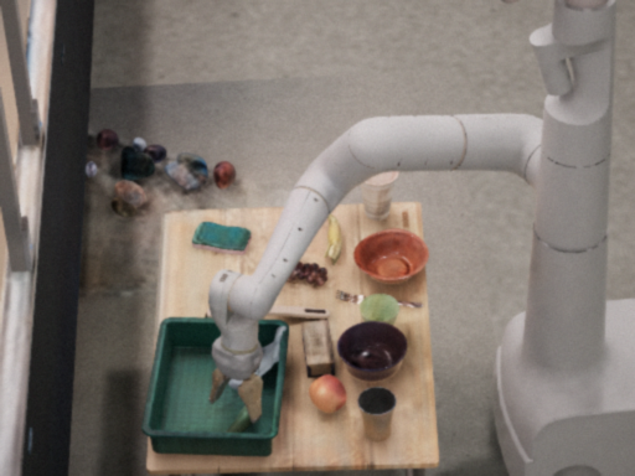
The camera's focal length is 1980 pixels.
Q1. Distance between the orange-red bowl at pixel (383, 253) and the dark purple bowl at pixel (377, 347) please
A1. ~1 ft

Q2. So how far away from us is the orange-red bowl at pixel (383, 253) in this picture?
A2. Depth: 14 ft.

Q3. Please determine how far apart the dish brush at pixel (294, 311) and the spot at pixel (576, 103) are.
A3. ~3 ft

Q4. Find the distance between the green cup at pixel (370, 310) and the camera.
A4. Approximately 14 ft.

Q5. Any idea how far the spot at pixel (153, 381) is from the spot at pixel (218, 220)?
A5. Around 2 ft, point to point.

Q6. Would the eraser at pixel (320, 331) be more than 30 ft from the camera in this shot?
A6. no

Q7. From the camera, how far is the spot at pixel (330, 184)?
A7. Approximately 13 ft.

